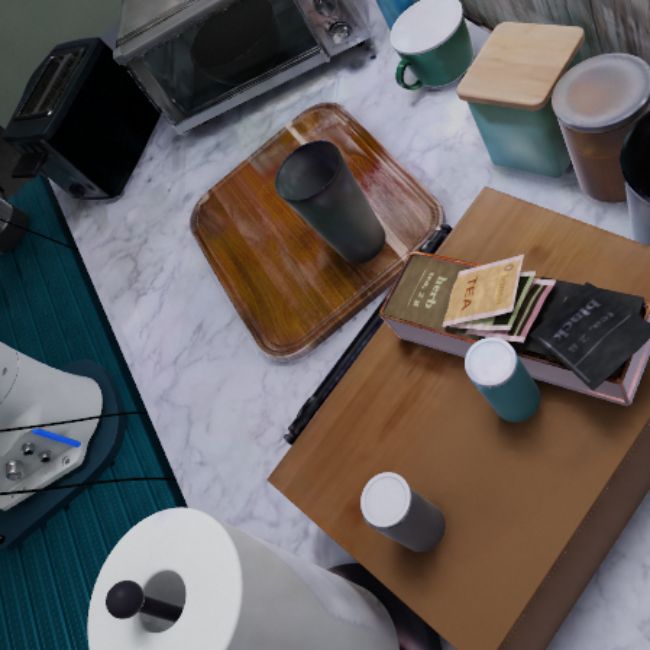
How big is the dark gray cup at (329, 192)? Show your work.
Real size: about 17.2 cm
Edge pixels: (290, 153), (383, 246)
Apparent size = sqrt((383 - 290)^2 + (246 - 153)^2) = 132 px
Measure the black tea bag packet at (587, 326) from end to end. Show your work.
Real size: about 7.3 cm
Edge pixels: (562, 304), (625, 360)
Apparent size = sqrt((625 - 562)^2 + (360 - 304)^2) = 84 px
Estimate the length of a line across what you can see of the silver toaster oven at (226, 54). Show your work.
Real size: about 35.2 cm
Edge pixels: (113, 54), (336, 54)
Apparent size = 336 - 113 = 223 px
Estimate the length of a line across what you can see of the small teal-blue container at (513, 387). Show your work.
Real size: about 4.2 cm
Edge pixels: (490, 403), (531, 377)
Apparent size = sqrt((531 - 490)^2 + (403 - 377)^2) = 49 px
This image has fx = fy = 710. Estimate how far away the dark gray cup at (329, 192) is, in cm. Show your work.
Distance from the camera = focal length * real size / apparent size = 710 * 17.2 / 132 = 92.5 cm
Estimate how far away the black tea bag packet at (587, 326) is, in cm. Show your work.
Distance from the camera = focal length * real size / apparent size = 710 * 7.3 / 84 = 61.7 cm
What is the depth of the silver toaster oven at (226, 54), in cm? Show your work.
Distance from the camera = focal length * real size / apparent size = 710 * 35.2 / 223 = 112.1 cm
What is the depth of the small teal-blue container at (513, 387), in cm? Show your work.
Distance from the camera = focal length * real size / apparent size = 710 * 4.2 / 49 = 60.9 cm
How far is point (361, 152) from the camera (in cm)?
106.8
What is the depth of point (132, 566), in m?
0.547
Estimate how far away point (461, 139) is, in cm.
101.6
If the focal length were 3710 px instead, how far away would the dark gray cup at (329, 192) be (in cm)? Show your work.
Distance from the camera = focal length * real size / apparent size = 3710 * 17.2 / 132 = 483.4 cm
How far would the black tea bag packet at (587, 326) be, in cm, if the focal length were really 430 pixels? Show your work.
Distance from the camera = focal length * real size / apparent size = 430 * 7.3 / 84 = 37.4 cm
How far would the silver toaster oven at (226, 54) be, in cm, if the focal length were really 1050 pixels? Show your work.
Distance from the camera = focal length * real size / apparent size = 1050 * 35.2 / 223 = 165.7 cm
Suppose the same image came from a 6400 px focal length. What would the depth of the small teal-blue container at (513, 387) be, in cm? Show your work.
Distance from the camera = focal length * real size / apparent size = 6400 * 4.2 / 49 = 548.6 cm
